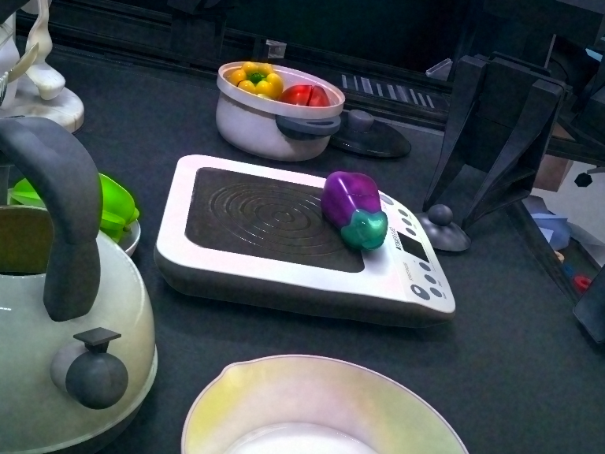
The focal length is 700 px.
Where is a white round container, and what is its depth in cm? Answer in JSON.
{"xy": [254, 135], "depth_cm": 60.1}
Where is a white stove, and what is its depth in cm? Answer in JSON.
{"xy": [230, 254], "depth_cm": 39.6}
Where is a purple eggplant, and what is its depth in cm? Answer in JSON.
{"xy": [348, 213], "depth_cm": 43.1}
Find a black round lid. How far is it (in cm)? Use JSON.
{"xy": [394, 146], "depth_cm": 69.8}
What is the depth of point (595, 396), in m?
0.414
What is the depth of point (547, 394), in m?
0.405
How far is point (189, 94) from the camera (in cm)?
73.1
